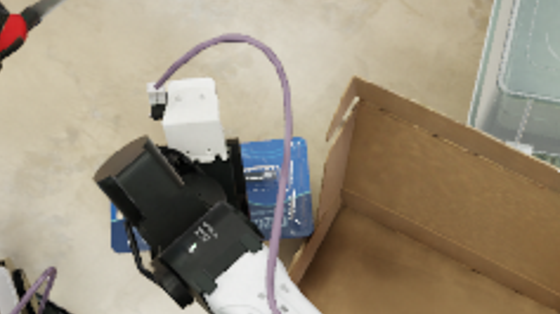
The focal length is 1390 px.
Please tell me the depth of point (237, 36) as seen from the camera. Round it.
About 1.1 m
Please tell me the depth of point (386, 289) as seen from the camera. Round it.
About 1.4 m
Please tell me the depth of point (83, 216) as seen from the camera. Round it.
About 1.5 m
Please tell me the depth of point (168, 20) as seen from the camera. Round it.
About 1.5 m
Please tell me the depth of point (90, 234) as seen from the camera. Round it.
About 1.5 m
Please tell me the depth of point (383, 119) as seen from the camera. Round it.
About 1.2 m
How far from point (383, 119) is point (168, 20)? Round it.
About 0.4 m
